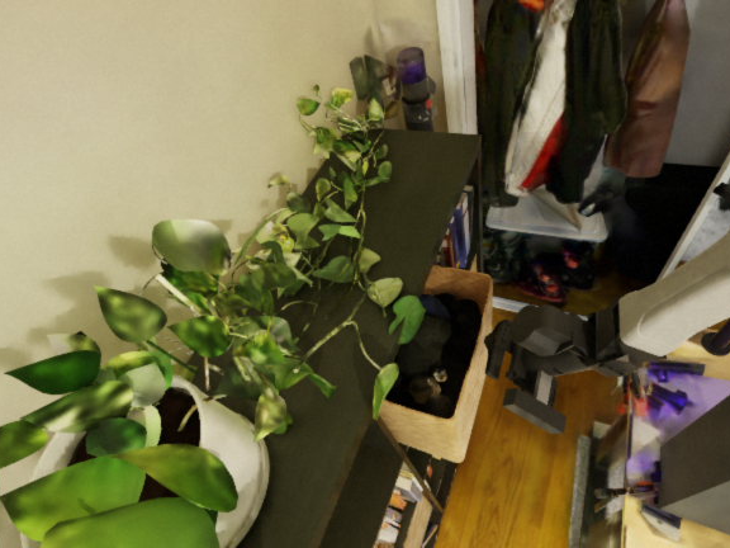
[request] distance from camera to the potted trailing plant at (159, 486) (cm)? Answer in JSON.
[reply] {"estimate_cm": 50.3}
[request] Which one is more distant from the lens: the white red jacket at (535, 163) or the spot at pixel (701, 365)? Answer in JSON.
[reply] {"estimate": "white red jacket at (535, 163)"}
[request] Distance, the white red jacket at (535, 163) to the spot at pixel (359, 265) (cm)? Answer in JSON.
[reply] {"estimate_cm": 108.6}
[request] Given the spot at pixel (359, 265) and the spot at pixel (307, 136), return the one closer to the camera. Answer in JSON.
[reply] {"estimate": "spot at pixel (359, 265)"}
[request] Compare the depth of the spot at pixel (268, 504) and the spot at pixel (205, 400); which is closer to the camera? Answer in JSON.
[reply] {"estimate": "spot at pixel (205, 400)"}
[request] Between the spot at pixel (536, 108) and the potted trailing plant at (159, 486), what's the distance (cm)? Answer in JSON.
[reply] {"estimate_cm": 147.0}
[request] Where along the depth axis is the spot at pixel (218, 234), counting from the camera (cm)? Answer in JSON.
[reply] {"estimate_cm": 59.5}
